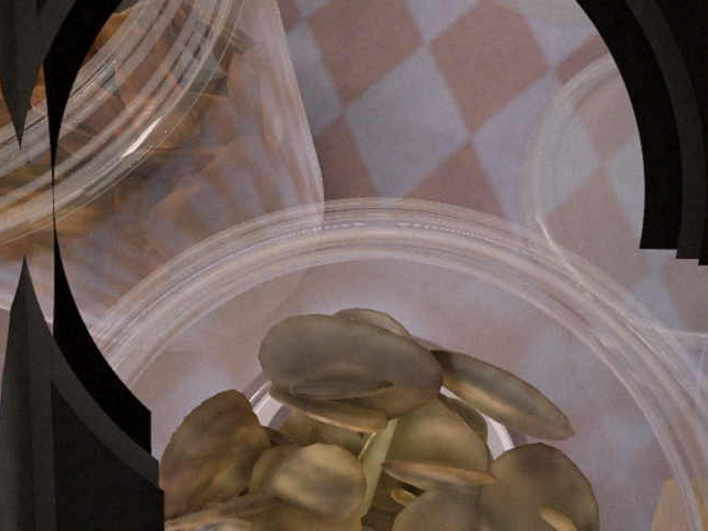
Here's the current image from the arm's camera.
Could you work out the distance between the dried slice at (321, 482) and point (396, 179)? Report lengths in mm.
100
how far is point (497, 90) from point (388, 329) in real life
Report lengths in mm.
105
Give me the range from the camera to the dried slice at (321, 482). Report lengths in mm.
132
So how far away from us is point (396, 179) in this picture? Report lengths in mm.
206
Is point (388, 329) set back farther from the camera than point (497, 90)?
No.
